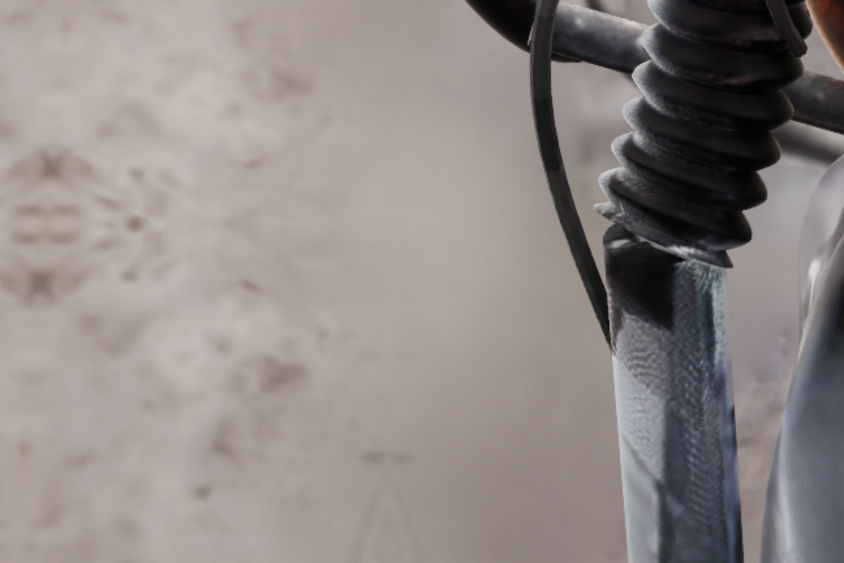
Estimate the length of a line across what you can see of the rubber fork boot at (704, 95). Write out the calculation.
Physical size ≈ 5.6 cm
Edge pixels: (631, 77), (791, 117)
Size in pixels = √((791 - 631)² + (117 - 77)²) = 165 px
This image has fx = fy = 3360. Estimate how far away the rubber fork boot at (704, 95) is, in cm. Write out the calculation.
Depth = focal length × physical size / size in pixels = 3360 × 5.6 / 165 = 114.0 cm
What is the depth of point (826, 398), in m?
1.06
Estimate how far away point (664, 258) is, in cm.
114.1
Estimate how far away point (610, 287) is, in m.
1.16
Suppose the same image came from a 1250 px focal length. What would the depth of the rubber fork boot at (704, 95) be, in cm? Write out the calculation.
Depth = focal length × physical size / size in pixels = 1250 × 5.6 / 165 = 42.4 cm
